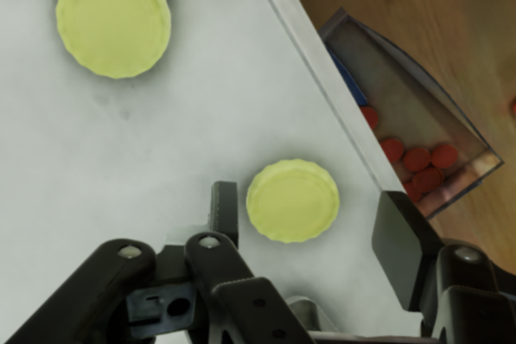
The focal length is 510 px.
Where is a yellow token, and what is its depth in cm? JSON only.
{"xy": [290, 192], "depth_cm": 17.7}
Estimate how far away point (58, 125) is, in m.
0.17
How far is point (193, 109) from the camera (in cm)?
16.7
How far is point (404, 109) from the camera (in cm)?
61.6
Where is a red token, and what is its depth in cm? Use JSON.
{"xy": [448, 156], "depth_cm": 64.4}
